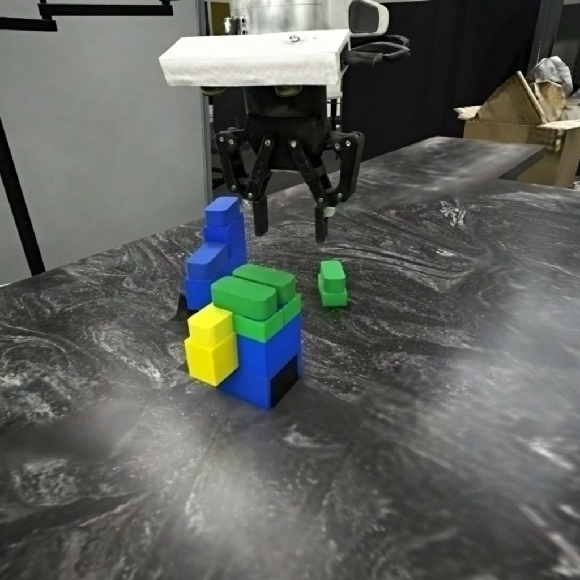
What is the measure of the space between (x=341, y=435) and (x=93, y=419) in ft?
0.75

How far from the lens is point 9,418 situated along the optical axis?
0.43 metres

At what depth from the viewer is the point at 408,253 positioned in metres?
0.75

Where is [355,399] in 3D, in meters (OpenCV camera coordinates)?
(0.064, 0.105, 0.443)

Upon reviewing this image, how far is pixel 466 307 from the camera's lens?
59.3 cm

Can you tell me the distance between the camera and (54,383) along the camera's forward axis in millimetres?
473

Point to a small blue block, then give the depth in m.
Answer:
[261, 365], 0.410 m

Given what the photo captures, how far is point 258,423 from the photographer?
0.42 metres

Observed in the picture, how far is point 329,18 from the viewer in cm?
36.0

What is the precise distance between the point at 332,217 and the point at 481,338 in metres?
0.46

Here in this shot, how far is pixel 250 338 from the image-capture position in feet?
1.32

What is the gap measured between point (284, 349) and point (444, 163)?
1.07m

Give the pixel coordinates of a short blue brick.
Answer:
(218, 227)

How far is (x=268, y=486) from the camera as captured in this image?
0.36m

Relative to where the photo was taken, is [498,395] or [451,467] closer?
[451,467]

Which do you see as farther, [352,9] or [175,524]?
[352,9]

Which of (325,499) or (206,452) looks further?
(206,452)

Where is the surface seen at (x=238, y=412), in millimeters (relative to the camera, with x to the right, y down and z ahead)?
(-48, 114, 431)

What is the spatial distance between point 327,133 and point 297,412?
0.835 ft
